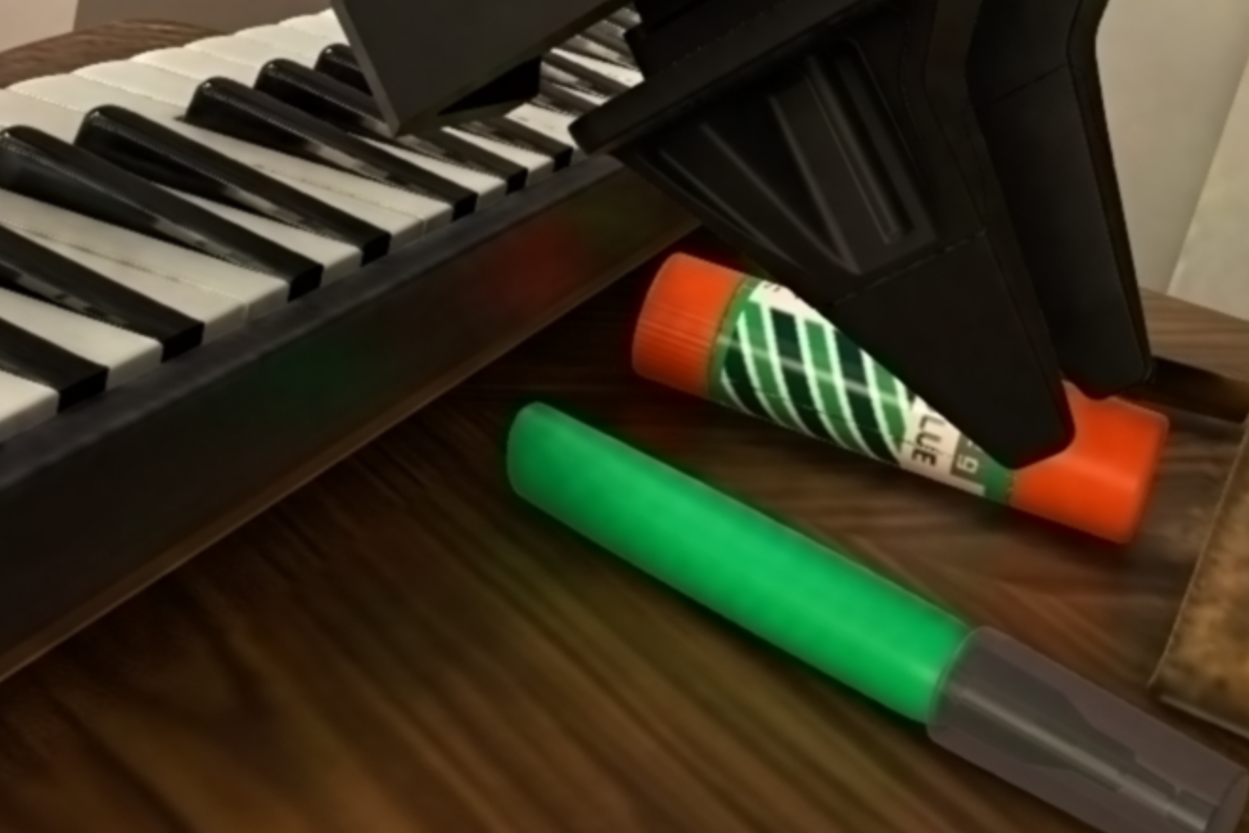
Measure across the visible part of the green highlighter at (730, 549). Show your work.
Real size: about 1.7 cm
Endpoints: (701, 603), (753, 509)
Apparent size = sqrt((753 - 701)^2 + (603 - 509)^2) = 107 px
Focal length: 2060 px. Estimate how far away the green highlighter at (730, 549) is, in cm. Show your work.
Distance = focal length * real size / apparent size = 2060 * 1.7 / 107 = 32.7 cm
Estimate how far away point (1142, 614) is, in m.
0.362
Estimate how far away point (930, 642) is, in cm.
29.8
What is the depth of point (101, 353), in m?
0.259
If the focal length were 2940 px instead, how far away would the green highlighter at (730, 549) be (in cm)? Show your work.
Distance = focal length * real size / apparent size = 2940 * 1.7 / 107 = 46.7 cm
